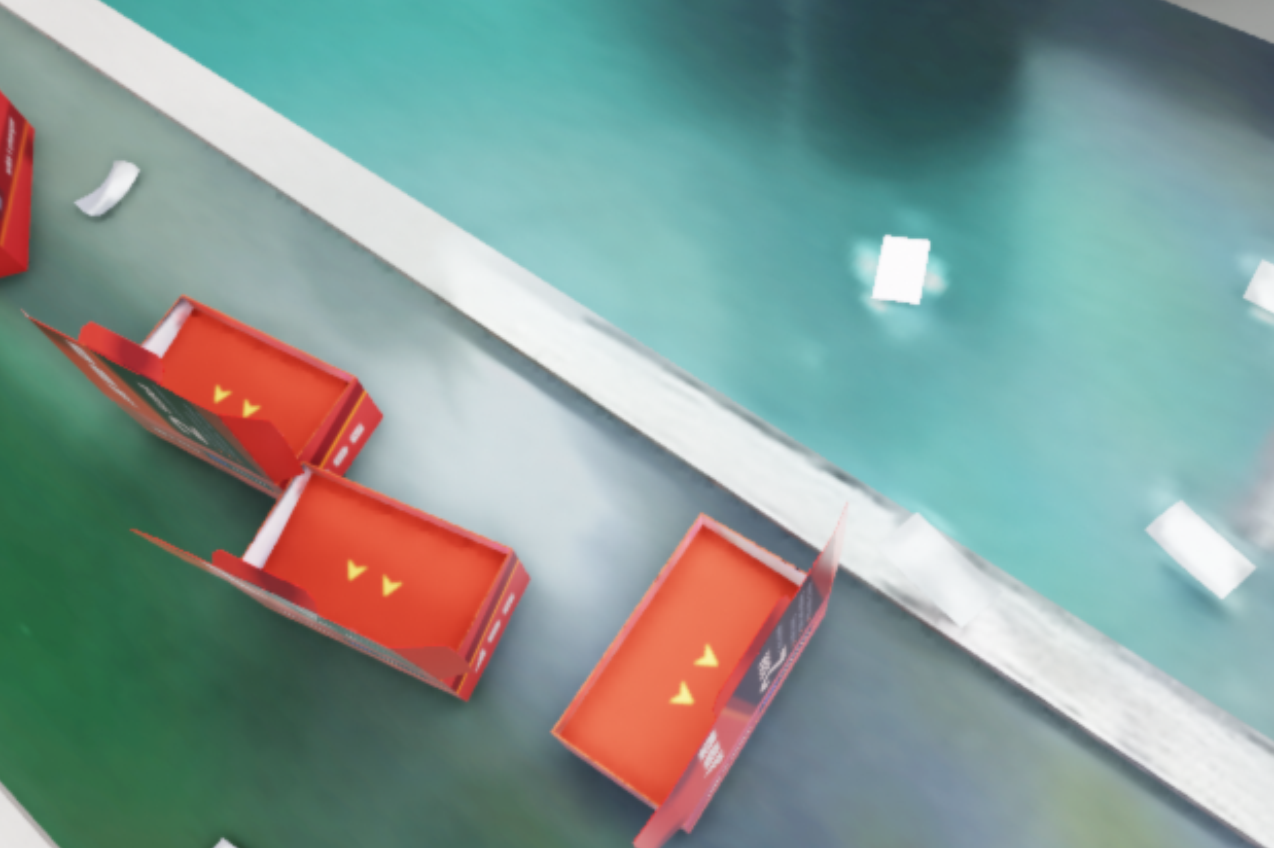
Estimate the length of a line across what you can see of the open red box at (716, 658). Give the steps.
Real size ≈ 8.5 cm
Edge pixels: (638, 606), (773, 696)
Size in pixels = √((773 − 638)² + (696 − 606)²) = 162 px
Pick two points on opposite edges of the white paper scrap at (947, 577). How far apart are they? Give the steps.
Real size ≈ 6.3 cm
Edge pixels: (895, 529), (981, 609)
Size in pixels = √((981 − 895)² + (609 − 529)²) = 117 px
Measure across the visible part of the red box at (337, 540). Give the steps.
Real size ≈ 8.5 cm
Edge pixels: (299, 621), (363, 486)
Size in pixels = √((363 − 299)² + (621 − 486)²) = 149 px
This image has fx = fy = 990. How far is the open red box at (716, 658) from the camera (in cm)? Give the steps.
Distance = focal length × real size / size in pixels = 990 × 8.5 / 162 = 51.9 cm
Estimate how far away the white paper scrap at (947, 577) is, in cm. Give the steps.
Distance = focal length × real size / size in pixels = 990 × 6.3 / 117 = 53.3 cm
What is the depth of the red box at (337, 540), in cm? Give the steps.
Distance = focal length × real size / size in pixels = 990 × 8.5 / 149 = 56.5 cm
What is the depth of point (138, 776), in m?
0.571
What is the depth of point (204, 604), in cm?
61.0
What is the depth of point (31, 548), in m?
0.639
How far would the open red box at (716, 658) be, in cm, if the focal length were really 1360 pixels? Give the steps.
Distance = focal length × real size / size in pixels = 1360 × 8.5 / 162 = 71.4 cm
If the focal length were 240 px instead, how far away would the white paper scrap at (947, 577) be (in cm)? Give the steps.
Distance = focal length × real size / size in pixels = 240 × 6.3 / 117 = 12.9 cm
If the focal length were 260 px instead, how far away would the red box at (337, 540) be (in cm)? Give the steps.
Distance = focal length × real size / size in pixels = 260 × 8.5 / 149 = 14.8 cm
